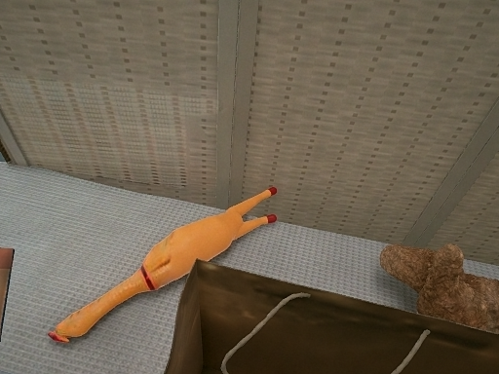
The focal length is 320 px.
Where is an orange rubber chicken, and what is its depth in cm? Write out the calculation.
Location: (219, 237)
Endpoints: (153, 247), (173, 280)
Size in pixels = sqrt((173 - 153)**2 + (280 - 247)**2) = 39 px
True size ~ 6.3 cm
Distance = focal length * true size / size in pixels = 320 * 6.3 / 39 = 51.7 cm
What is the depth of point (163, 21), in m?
0.487
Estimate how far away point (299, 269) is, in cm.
58.4
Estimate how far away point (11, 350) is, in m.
0.446
